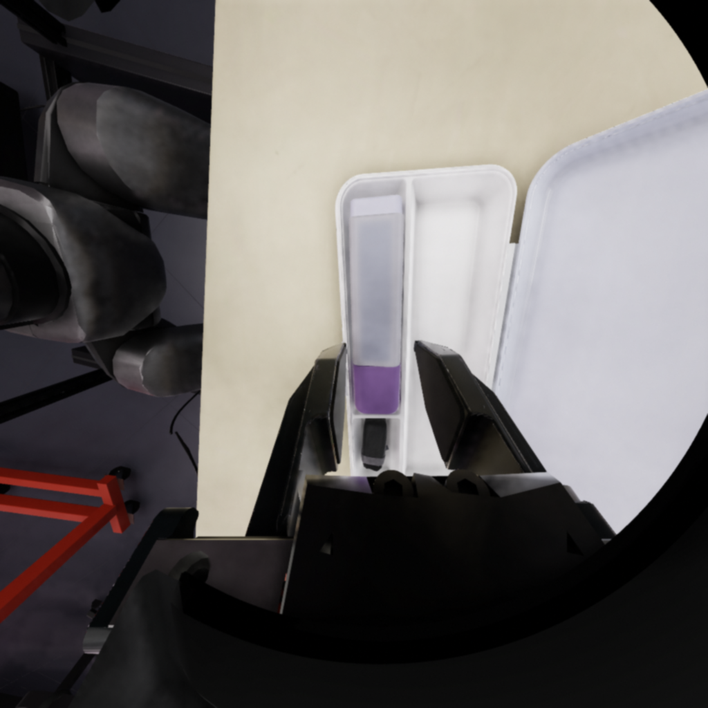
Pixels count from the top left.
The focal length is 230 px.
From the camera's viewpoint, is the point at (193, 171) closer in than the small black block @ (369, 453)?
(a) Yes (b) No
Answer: b
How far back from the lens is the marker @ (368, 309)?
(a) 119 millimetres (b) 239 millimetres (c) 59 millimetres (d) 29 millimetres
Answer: a
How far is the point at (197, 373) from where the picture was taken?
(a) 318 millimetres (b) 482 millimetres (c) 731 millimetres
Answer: a
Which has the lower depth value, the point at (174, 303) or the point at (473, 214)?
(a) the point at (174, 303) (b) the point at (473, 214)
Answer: b
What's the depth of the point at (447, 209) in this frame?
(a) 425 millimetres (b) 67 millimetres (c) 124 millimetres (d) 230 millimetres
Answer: c
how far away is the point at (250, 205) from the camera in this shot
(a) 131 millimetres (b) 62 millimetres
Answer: a
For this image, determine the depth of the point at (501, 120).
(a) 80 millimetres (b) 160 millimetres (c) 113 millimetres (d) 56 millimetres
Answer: c
